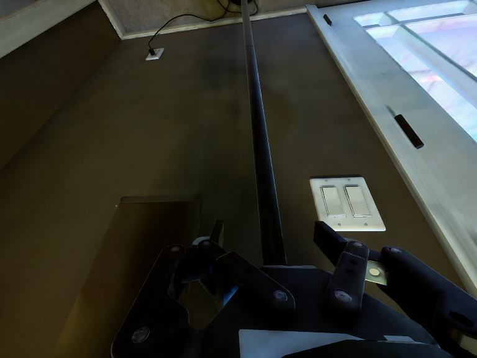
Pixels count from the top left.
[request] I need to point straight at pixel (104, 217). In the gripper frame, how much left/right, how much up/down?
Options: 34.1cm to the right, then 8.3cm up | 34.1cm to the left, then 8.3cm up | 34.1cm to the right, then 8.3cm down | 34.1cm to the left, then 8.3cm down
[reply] 34.1cm to the left, then 8.3cm down
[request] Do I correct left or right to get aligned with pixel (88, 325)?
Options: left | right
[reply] left
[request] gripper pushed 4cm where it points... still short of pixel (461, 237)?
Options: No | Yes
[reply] Yes
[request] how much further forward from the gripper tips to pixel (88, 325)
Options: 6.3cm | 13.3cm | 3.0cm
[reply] 6.3cm
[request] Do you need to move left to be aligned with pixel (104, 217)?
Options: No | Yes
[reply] Yes
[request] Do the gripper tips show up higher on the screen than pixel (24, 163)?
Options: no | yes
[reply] no
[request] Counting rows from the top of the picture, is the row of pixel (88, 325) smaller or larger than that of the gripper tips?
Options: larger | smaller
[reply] larger
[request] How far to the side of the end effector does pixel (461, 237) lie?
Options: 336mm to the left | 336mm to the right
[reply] 336mm to the right
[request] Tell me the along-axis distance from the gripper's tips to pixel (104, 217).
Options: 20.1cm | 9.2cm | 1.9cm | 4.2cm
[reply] 20.1cm
